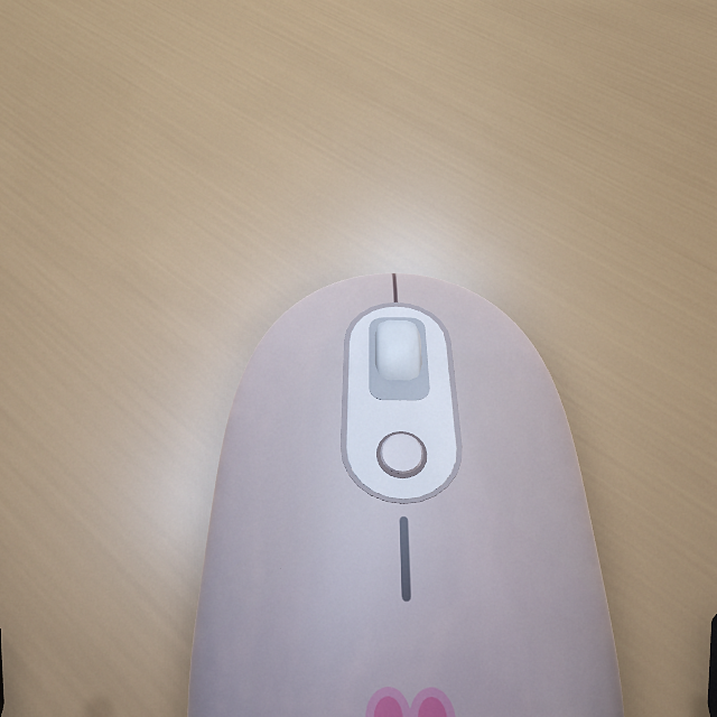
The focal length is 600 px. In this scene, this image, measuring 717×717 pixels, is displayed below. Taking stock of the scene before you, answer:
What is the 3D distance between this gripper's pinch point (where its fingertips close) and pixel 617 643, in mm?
50

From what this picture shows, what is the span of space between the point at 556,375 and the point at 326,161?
83 millimetres

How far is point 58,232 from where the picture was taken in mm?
150

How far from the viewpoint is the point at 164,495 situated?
0.115 m

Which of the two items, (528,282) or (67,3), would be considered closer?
(528,282)

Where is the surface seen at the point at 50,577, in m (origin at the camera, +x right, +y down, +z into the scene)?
(-0.055, 0.039, 0.108)

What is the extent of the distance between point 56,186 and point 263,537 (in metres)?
0.121

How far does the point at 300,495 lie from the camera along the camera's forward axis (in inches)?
3.42

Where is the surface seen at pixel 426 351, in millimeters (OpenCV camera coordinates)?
(11, -1, 101)

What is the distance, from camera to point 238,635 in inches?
3.07

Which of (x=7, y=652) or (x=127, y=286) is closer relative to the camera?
(x=7, y=652)

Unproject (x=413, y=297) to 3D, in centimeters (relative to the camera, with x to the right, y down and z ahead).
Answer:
(1.0, -1.1, 11.0)

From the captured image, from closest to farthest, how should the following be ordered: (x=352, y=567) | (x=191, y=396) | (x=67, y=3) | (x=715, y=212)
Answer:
(x=352, y=567)
(x=191, y=396)
(x=715, y=212)
(x=67, y=3)

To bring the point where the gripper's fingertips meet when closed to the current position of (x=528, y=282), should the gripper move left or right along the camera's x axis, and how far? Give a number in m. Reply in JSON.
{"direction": "right", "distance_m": 0.040}

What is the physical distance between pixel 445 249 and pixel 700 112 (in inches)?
3.59

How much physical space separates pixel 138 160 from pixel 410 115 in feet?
0.252

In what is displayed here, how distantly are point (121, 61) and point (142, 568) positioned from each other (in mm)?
155

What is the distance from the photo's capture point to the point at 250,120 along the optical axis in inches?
6.71

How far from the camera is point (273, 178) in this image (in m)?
0.158

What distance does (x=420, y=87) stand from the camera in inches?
6.97

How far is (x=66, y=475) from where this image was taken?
0.385 ft

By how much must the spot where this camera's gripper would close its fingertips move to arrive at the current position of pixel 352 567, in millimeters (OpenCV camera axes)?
(0, -13, 0)

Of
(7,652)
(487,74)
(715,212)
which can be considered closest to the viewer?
(7,652)

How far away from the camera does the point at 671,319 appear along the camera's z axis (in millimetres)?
135

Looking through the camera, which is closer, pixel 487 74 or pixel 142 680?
pixel 142 680

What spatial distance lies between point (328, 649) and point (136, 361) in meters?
0.080
